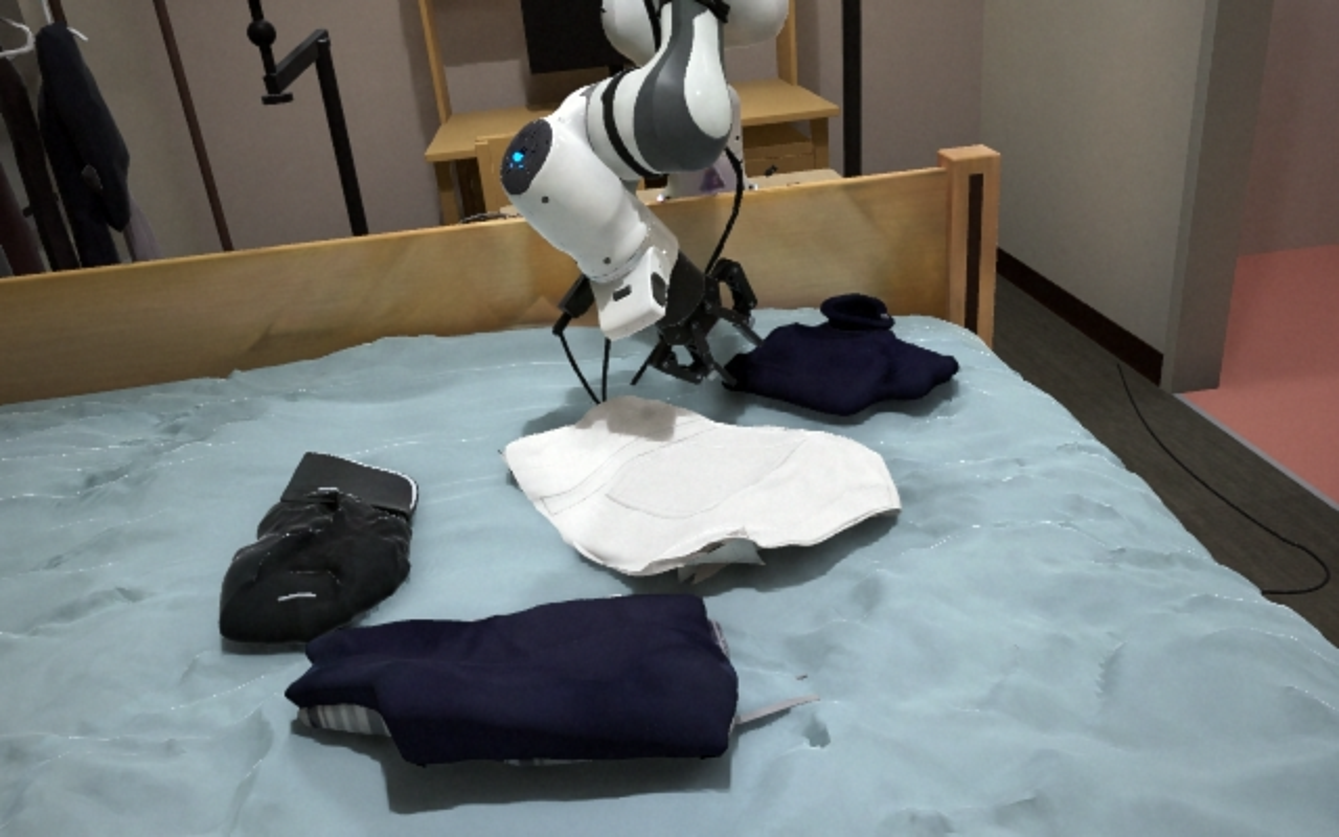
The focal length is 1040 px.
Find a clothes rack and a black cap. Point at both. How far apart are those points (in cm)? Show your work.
Clothes rack: pixel (93, 189), depth ≈ 205.2 cm
Black cap: pixel (273, 589), depth ≈ 82.1 cm
Gap in the image plane ≈ 101.6 cm
Depth gap = 205.2 - 82.1 = 123.1 cm
Straight-line distance = √(gap in the image plane² + depth gap²) = √(101.6² + 123.1²) = 159.6 cm
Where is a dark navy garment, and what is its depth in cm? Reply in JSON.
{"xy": [829, 381], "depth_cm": 110.5}
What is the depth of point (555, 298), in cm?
134.2
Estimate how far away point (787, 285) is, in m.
1.369
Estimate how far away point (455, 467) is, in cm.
106.5
